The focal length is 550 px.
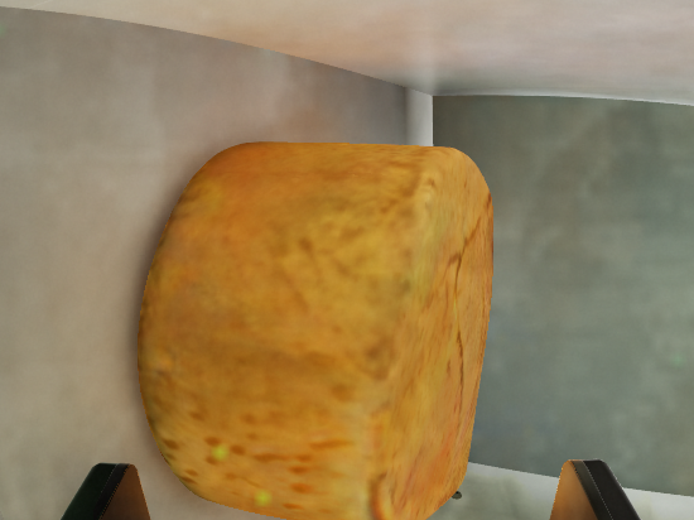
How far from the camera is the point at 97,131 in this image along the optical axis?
0.10m

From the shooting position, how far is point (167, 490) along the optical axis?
0.12 meters

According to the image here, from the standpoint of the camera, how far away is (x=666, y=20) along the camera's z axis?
97 mm

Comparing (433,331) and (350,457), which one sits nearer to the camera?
(350,457)

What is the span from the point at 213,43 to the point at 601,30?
0.10 meters

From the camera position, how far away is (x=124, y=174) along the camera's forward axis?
0.357 ft

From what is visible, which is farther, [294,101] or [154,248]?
[294,101]

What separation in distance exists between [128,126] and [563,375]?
28.2 centimetres

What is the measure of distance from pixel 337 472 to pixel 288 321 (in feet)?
0.11

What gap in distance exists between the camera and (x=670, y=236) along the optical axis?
0.866ft

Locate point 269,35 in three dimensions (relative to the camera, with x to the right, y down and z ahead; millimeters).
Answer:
(-20, -59, 135)

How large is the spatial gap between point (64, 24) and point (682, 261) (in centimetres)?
29.9

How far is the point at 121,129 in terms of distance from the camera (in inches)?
4.21

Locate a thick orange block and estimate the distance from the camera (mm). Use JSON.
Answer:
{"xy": [256, 309], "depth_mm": 104}

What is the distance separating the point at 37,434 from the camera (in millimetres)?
89

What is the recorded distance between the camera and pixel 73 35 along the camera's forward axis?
9.2 centimetres

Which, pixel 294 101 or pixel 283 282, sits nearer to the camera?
pixel 283 282

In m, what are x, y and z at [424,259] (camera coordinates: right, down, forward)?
(0.015, 0.000, 0.107)
